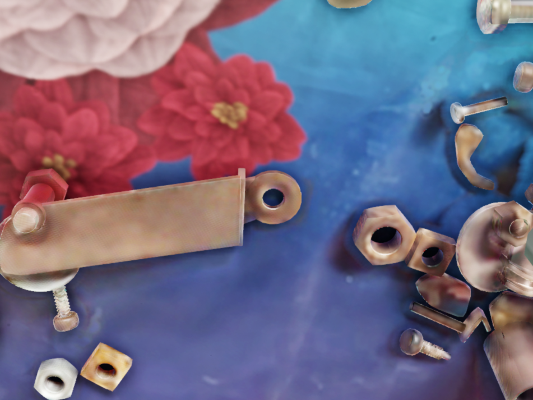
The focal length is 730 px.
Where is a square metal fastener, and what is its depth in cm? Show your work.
Position in the image: (89, 371)
Edges: (95, 383), (117, 350)
Size in pixels = √((117 − 95)² + (383 − 350)²) = 40 px
Real size ≈ 1.4 cm
Distance = focal length × real size / size in pixels = 730 × 1.4 / 40 = 25.5 cm
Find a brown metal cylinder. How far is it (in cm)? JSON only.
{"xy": [522, 370], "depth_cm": 23.2}
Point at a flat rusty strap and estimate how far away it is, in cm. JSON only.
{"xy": [36, 245], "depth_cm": 22.0}
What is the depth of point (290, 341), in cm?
25.6
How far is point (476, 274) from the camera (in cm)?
22.4
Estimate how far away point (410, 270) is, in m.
0.245
